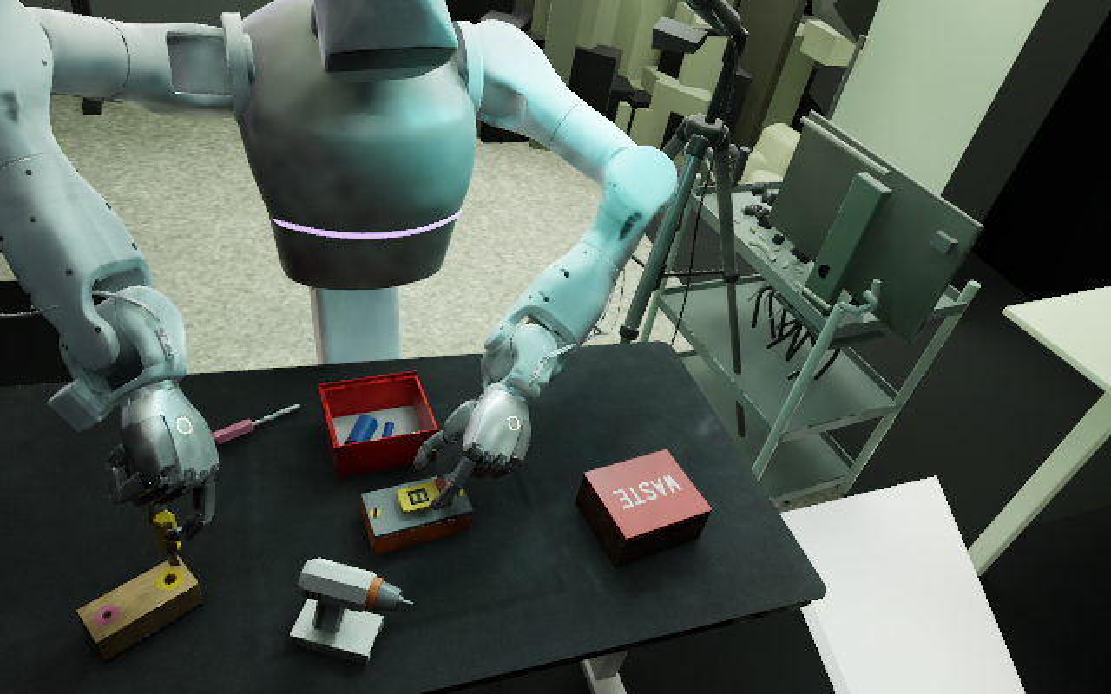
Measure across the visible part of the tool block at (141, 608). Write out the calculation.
Real size ≈ 7.0 cm
Endpoints: (126, 583), (156, 633)
Size in the image = √((156 − 126)² + (633 − 583)²) = 58 px
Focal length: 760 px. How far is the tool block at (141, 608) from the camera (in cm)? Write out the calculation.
Distance from the camera = focal length × real size ÷ size in the image = 760 × 7.0 ÷ 58 = 91.7 cm
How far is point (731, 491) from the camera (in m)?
1.24
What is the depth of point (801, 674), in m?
1.83
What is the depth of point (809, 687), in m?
1.80
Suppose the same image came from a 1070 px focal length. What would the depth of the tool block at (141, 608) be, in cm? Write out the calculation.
Distance from the camera = focal length × real size ÷ size in the image = 1070 × 7.0 ÷ 58 = 129.1 cm
